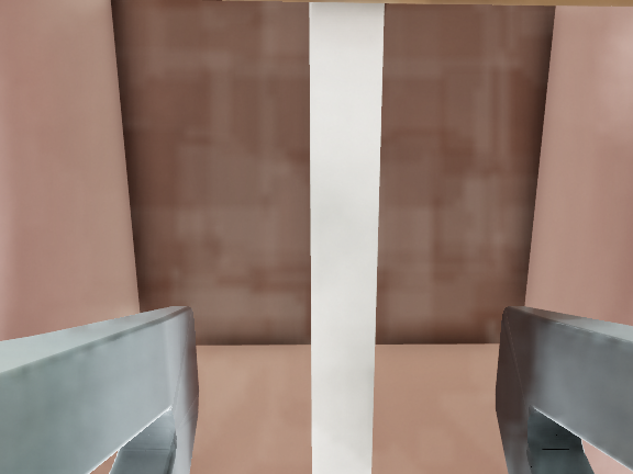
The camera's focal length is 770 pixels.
<question>Estimate the camera's range to the surface at [393, 195]. (in centimetres) A rough figure will do. Digits only.</question>
<answer>17</answer>
<question>depth from camera for the surface at [85, 33]
(in centimetres) A rough figure will do. Digits only.</question>
<answer>14</answer>
<question>What's the camera's distance to the surface at [451, 108]? (in centimetres) A rough figure will do. Digits only.</question>
<answer>17</answer>
<question>Tell which is farther away: the surface at [611, 178] or the surface at [155, 441].</question>
<answer>surface at [611, 178]</answer>
<question>What's the z-distance of the surface at [584, 463] from the camera? (in centimetres) A rough figure will do. Digits only.</question>
<answer>8</answer>
<question>Looking at this photo, what's the depth of the surface at [153, 432]? (in centimetres) A rough figure will do. Digits only.</question>
<answer>8</answer>
